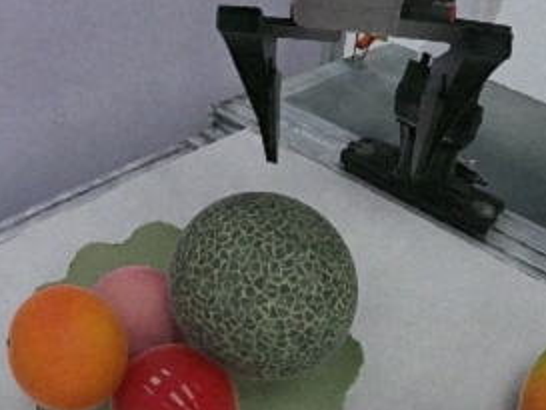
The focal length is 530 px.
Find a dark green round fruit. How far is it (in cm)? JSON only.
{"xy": [251, 279], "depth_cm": 27.5}
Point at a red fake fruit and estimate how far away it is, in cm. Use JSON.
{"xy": [163, 387], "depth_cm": 26.3}
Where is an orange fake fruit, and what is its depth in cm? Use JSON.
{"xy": [79, 357], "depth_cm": 24.4}
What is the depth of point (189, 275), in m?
0.286
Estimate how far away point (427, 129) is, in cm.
30.6
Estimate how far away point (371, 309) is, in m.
0.445
